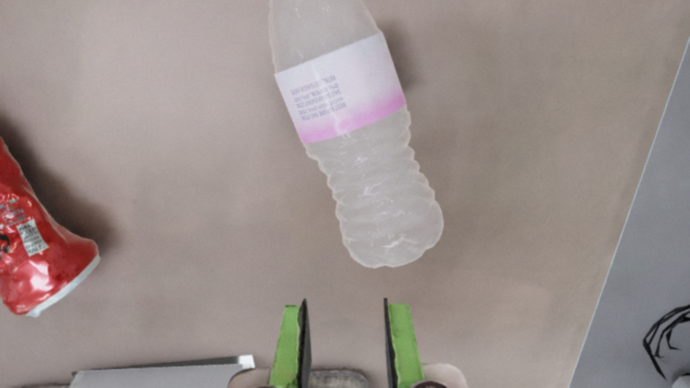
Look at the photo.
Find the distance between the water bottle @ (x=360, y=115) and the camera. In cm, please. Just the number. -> 22
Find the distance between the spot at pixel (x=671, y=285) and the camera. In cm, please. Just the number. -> 132
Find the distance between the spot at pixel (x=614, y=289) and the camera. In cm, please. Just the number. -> 132
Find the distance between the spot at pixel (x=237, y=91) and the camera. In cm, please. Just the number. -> 27
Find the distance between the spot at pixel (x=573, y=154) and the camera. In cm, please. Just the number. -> 28
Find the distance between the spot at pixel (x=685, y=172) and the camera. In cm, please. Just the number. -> 120
